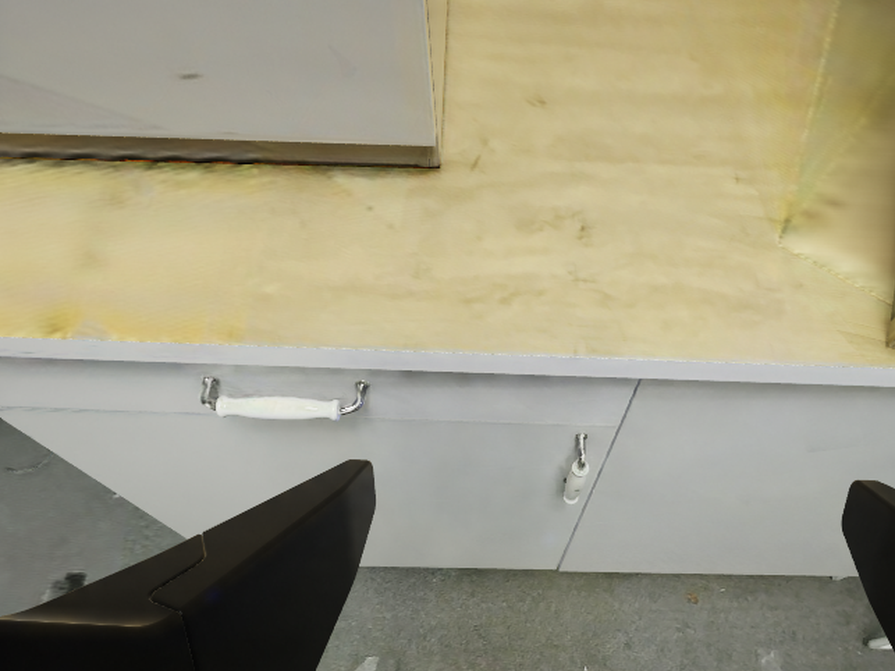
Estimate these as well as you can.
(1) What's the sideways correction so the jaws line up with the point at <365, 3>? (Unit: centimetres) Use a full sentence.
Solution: Seen from the wrist camera, the point at <365, 3> is offset from the fingertips by 13.7 centimetres left.
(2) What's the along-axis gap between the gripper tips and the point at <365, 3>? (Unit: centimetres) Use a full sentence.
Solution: The along-axis distance from the fingertips to the point at <365, 3> works out to 36.2 centimetres.
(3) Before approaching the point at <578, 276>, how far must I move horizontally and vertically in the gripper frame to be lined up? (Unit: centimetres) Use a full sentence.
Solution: In gripper coordinates, pointing the fingers straight at the point at <578, 276> calls for a shift of 0.5 centimetres right and 4.7 centimetres down.
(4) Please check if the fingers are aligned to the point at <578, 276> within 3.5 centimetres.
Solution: No.
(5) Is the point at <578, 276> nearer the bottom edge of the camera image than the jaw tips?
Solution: No.
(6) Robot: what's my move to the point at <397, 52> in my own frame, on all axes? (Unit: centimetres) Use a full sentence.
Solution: Reaching the point at <397, 52> means the fingers travel 12.4 centimetres left, 11.2 centimetres up and 38.4 centimetres forward.
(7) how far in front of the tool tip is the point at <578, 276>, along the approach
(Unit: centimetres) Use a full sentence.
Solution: The along-axis distance from the fingertips to the point at <578, 276> works out to 40.3 centimetres.
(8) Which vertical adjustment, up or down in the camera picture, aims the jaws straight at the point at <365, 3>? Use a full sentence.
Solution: To point right at the point at <365, 3>, the image-frame shift for the gripper is up.
